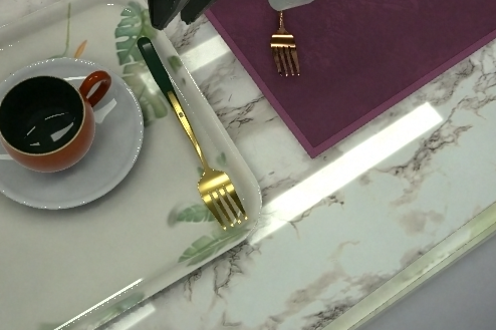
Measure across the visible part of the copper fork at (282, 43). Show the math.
Real size ≈ 2.7 cm
Edge pixels: (271, 46), (295, 41)
Size in pixels = √((295 - 271)² + (46 - 41)²) = 25 px
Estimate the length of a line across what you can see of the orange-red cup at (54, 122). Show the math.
Real size ≈ 8.4 cm
Edge pixels: (51, 75), (59, 170)
Size in pixels = √((59 - 51)² + (170 - 75)²) = 95 px
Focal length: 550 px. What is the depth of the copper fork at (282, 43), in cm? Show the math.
Depth = focal length · real size / size in pixels = 550 · 2.7 / 25 = 59.4 cm
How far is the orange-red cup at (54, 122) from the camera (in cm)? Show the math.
Depth = focal length · real size / size in pixels = 550 · 8.4 / 95 = 48.6 cm
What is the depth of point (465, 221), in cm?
53.0
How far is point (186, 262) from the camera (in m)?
0.49
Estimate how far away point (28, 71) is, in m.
0.54
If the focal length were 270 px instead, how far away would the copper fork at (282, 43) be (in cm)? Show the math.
Depth = focal length · real size / size in pixels = 270 · 2.7 / 25 = 29.2 cm
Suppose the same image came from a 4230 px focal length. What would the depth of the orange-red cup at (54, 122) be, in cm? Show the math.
Depth = focal length · real size / size in pixels = 4230 · 8.4 / 95 = 374.0 cm
